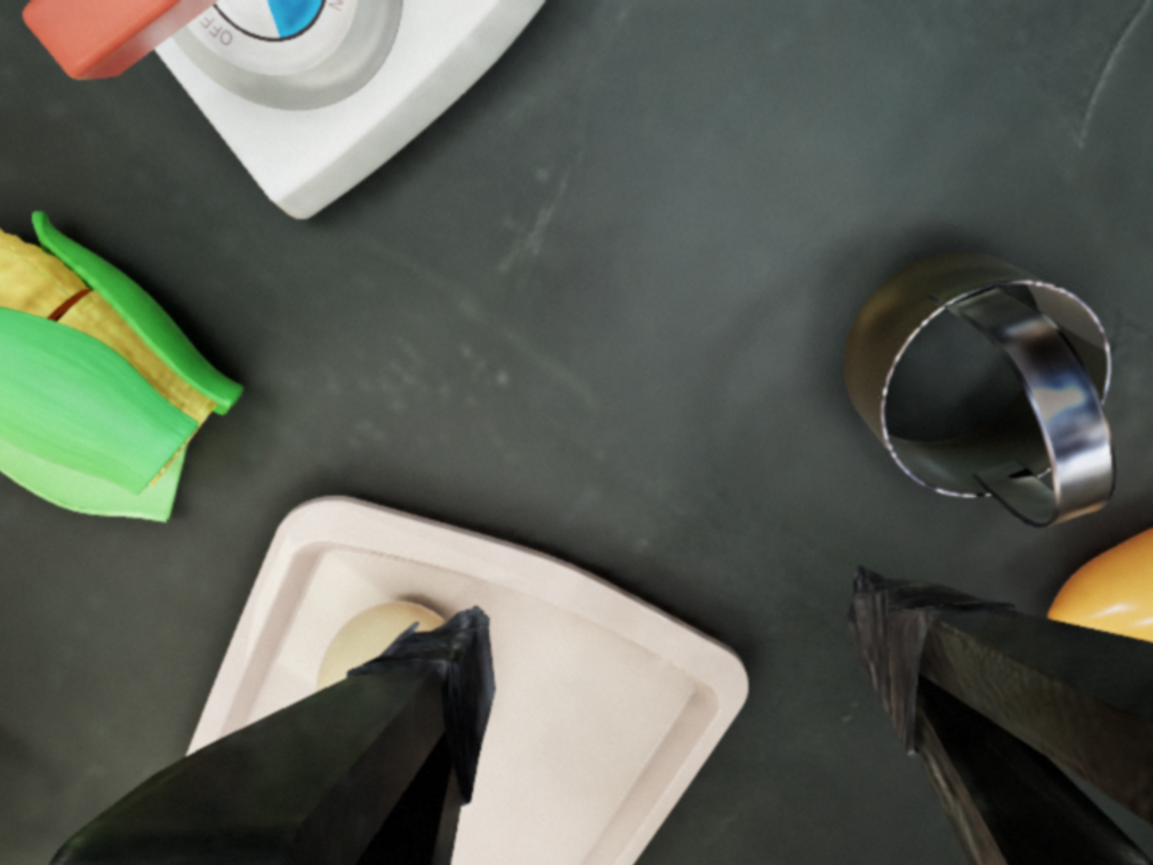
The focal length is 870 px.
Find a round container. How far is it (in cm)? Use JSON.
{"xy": [1000, 458], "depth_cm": 23.6}
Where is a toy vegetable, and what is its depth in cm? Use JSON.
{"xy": [87, 395], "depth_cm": 18.7}
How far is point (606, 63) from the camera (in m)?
0.201
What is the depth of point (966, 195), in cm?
22.2
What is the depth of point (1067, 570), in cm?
27.9
